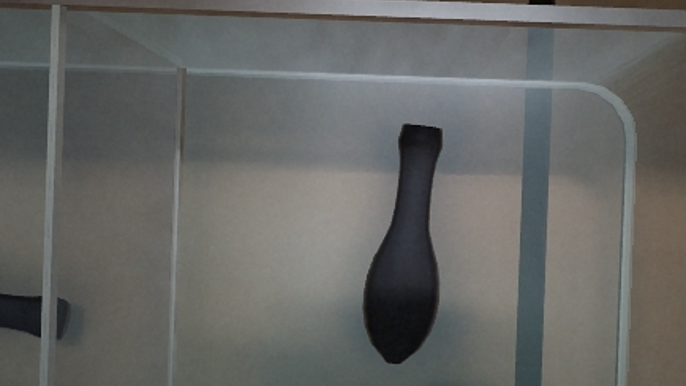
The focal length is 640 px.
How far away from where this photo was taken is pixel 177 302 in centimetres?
13.5

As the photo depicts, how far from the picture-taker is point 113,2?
0.283 feet

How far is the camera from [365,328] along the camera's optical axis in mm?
129

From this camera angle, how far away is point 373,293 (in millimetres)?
127

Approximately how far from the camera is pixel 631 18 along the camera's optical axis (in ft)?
0.26

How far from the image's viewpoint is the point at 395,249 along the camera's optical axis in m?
0.13

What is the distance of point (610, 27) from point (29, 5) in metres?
0.08

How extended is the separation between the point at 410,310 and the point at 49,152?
7.1 cm

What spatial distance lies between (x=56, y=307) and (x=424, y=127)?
7.1cm

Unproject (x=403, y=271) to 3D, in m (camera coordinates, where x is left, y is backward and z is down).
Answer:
(-0.012, -0.126, 0.015)

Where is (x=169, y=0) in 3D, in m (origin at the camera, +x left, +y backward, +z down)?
(0.022, -0.085, -0.025)

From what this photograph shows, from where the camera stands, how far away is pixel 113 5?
0.283 ft

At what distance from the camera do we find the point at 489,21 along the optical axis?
3.24 inches

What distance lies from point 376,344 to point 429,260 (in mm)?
20

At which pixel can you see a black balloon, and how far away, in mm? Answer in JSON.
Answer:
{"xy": [402, 271], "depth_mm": 126}
